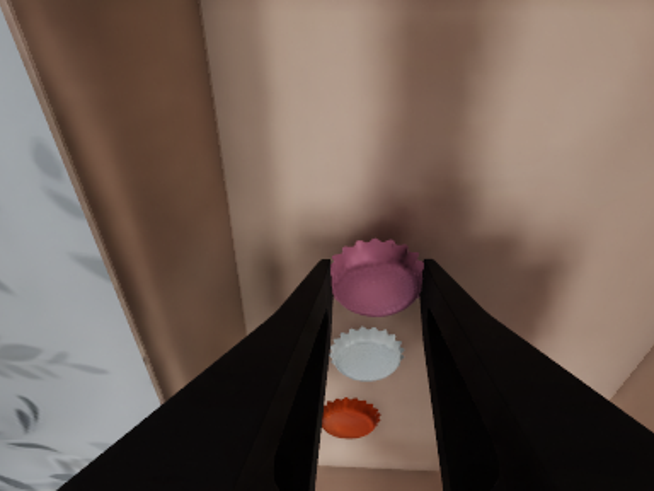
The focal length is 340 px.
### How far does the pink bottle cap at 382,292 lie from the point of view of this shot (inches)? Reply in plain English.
The distance from the camera to the pink bottle cap at 382,292 is 3.9 inches.

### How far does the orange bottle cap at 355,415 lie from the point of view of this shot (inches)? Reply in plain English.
The distance from the camera to the orange bottle cap at 355,415 is 6.2 inches.

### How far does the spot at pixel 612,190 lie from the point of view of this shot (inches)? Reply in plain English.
The distance from the camera to the spot at pixel 612,190 is 3.6 inches.

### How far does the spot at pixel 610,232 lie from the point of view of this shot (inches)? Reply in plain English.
The distance from the camera to the spot at pixel 610,232 is 3.9 inches.

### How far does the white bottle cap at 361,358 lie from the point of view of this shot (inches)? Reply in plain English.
The distance from the camera to the white bottle cap at 361,358 is 5.3 inches.

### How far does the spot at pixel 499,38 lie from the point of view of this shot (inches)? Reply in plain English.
The distance from the camera to the spot at pixel 499,38 is 3.0 inches.

